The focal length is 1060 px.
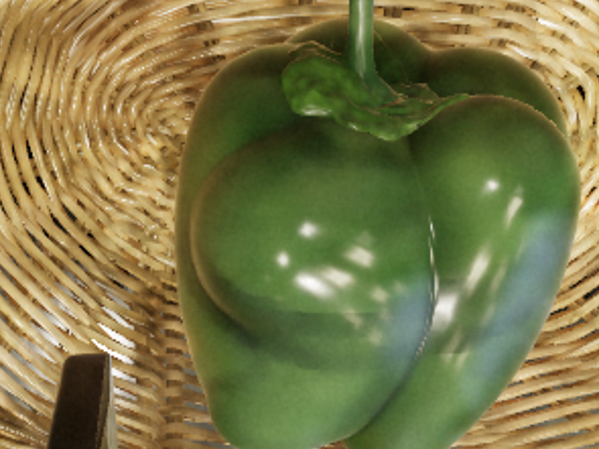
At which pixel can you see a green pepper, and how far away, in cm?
(336, 277), 18.2 cm

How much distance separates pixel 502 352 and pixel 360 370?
0.026m

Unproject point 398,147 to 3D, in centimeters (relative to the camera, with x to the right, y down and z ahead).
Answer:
(1.8, -1.4, 19.2)

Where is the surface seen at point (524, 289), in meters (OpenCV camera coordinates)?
(0.039, 0.011, 0.191)

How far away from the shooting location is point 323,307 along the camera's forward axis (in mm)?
184

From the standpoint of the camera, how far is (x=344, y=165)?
0.184 meters

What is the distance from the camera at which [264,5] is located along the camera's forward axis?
0.817 ft

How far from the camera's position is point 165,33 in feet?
0.809

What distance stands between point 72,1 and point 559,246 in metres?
0.117

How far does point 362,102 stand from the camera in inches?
7.83

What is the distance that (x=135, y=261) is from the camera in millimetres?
260

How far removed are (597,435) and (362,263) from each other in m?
0.097

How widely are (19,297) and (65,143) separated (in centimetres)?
4.2

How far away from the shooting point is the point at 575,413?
256mm

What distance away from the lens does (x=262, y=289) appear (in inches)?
7.23
